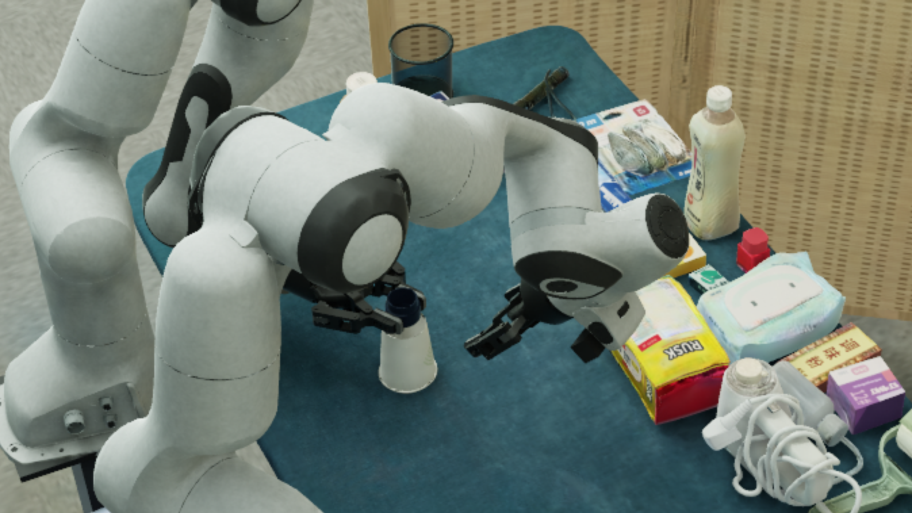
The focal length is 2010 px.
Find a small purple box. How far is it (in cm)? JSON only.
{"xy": [870, 402], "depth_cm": 234.4}
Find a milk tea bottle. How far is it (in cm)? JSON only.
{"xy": [715, 153], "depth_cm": 251.1}
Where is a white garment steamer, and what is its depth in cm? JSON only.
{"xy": [725, 429], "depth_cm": 229.0}
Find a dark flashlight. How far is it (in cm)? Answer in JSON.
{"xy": [556, 77], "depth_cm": 283.9}
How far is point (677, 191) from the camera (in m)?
2.69
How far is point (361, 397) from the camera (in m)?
2.44
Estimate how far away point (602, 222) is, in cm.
203.4
